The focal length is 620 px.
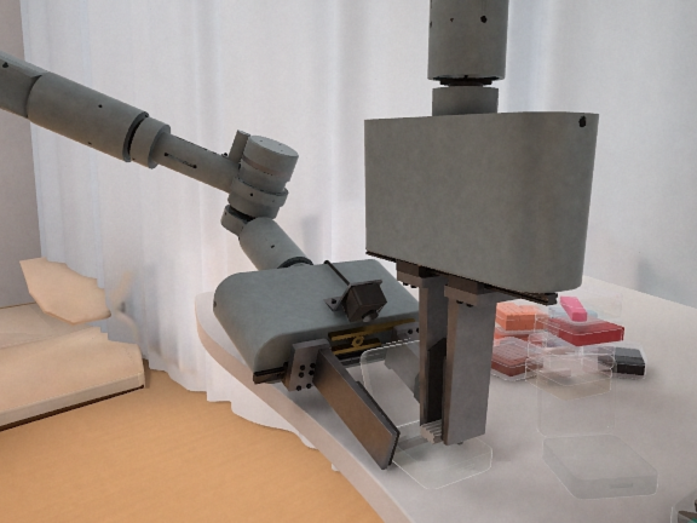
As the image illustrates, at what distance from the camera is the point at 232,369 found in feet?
1.974

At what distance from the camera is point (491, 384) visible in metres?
0.526

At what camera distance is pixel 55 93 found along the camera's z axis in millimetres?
588

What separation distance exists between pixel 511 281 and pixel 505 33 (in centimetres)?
13.3

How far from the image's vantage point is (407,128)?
34.7cm

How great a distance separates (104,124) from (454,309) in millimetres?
408

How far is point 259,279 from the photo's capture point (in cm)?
48.8

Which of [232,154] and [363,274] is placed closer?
[363,274]

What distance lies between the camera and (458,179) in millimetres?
315

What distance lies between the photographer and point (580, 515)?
1.109 ft

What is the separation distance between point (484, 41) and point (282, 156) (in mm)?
299

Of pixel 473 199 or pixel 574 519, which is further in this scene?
pixel 574 519

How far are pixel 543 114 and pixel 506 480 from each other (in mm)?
224

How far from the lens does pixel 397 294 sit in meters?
0.507

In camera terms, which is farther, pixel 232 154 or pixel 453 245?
pixel 232 154

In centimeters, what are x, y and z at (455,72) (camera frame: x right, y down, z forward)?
(5.5, -9.8, 31.8)

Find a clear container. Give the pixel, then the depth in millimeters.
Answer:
(581, 470), 382 millimeters

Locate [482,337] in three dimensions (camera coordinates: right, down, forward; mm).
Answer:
(76, 43, 352)
